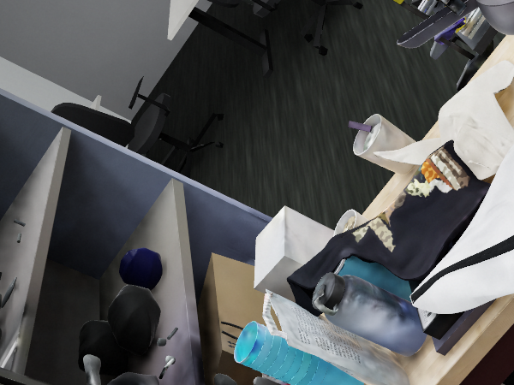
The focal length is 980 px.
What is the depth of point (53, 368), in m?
2.56
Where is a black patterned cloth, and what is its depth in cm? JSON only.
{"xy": [430, 209], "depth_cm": 179.6}
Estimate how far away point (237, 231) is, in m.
2.96
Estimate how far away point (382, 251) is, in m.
1.79
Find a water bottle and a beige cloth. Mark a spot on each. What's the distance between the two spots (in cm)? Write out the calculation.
Water bottle: pixel (367, 306), depth ≈ 170.1 cm
Beige cloth: pixel (482, 134), depth ≈ 184.6 cm
Offset in the image plane ≈ 35.8 cm
Depth offset = 184.6 − 170.1 = 14.5 cm
Straight-line distance = √(offset in the image plane² + depth offset²) = √(35.8² + 14.5²) = 38.6 cm
